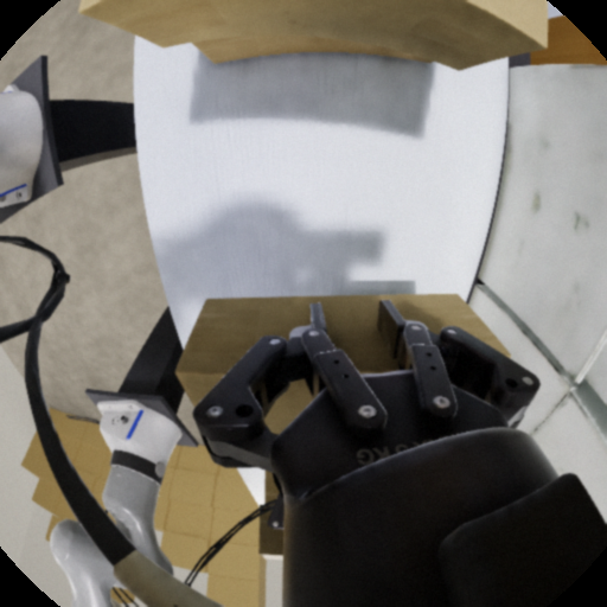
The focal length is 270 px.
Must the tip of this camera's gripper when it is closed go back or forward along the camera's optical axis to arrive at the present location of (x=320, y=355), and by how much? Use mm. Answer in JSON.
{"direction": "back", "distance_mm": 71}

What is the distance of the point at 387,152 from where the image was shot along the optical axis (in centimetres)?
23.8

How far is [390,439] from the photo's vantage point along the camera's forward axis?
70 millimetres

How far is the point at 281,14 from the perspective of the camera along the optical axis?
86 mm

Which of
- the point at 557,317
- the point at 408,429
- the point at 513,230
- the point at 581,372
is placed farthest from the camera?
the point at 513,230

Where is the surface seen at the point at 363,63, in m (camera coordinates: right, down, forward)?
(0.059, -0.236, 0.184)

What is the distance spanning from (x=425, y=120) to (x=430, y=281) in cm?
20.1

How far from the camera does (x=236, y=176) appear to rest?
25.3cm

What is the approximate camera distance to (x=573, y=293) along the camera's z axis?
0.16 meters

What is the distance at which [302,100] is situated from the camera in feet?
0.69

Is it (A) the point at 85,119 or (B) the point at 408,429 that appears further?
(A) the point at 85,119

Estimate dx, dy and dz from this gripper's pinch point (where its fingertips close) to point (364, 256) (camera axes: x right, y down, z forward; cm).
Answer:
(4.2, -6.3, 13.5)

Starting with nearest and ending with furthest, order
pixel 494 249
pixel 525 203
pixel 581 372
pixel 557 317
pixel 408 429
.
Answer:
pixel 408 429 → pixel 581 372 → pixel 557 317 → pixel 525 203 → pixel 494 249

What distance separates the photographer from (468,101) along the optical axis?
0.19 metres

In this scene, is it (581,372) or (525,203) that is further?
(525,203)

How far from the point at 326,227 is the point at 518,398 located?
251 millimetres

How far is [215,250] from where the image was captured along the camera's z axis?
11.90 inches

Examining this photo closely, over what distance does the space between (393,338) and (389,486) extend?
11.2 centimetres

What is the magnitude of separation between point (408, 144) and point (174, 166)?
25.1 centimetres

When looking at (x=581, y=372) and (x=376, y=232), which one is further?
(x=376, y=232)

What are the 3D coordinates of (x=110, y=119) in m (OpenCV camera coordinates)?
(-0.387, -0.371, 0.348)

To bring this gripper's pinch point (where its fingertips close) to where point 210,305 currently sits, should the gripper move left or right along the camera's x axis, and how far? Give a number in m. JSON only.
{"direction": "left", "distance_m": 0.104}

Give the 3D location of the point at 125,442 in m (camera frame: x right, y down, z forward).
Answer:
(-0.350, 0.274, 0.395)

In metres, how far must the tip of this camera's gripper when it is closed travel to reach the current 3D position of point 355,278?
0.16

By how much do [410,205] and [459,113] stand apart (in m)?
0.13

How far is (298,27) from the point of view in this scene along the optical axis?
0.338 ft

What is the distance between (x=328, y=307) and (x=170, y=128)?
0.25m
